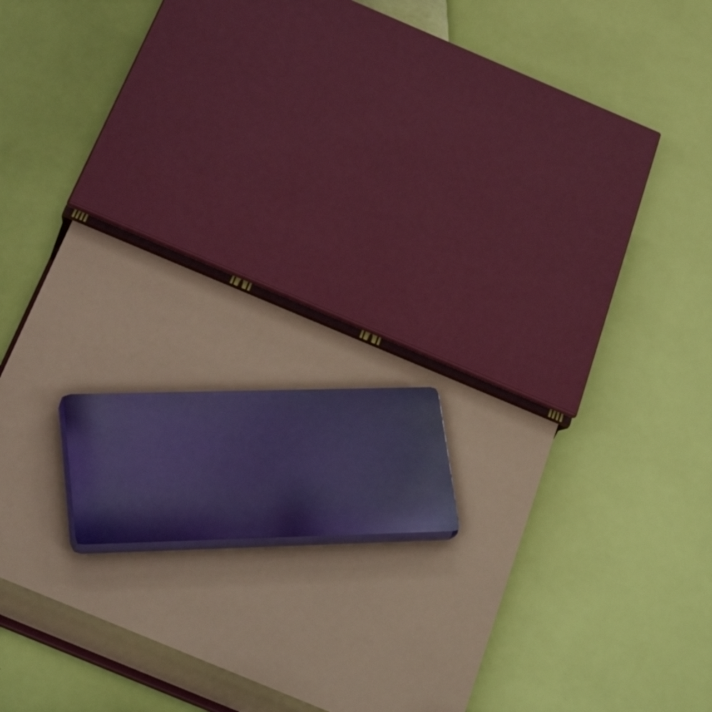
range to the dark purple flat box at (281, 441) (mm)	927
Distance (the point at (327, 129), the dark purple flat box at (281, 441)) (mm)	150
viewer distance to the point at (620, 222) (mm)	1022
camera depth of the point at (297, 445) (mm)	928
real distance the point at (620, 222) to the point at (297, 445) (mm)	188
